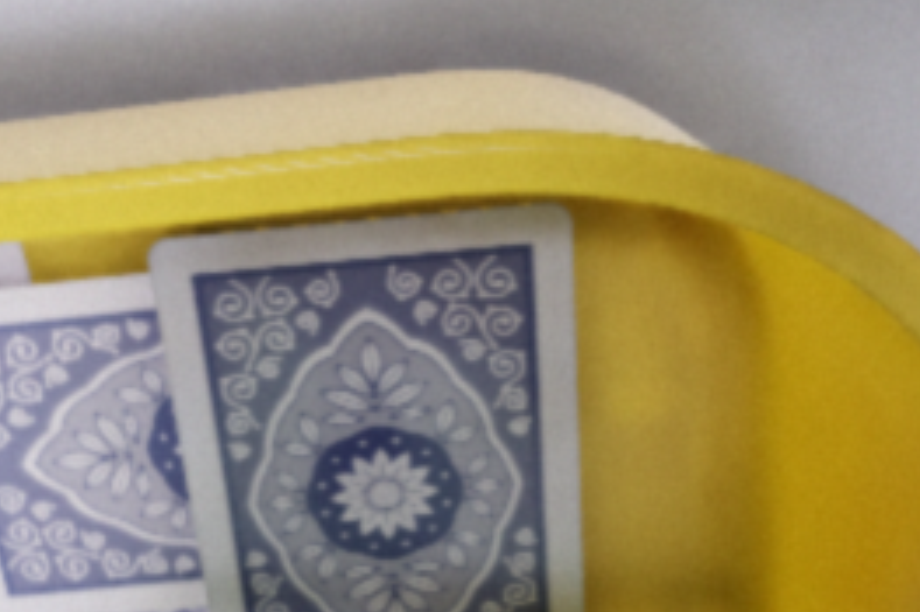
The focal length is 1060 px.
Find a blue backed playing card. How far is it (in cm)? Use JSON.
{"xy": [425, 473], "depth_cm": 15.4}
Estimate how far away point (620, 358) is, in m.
0.15
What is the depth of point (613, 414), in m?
0.15
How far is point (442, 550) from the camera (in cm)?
15.9
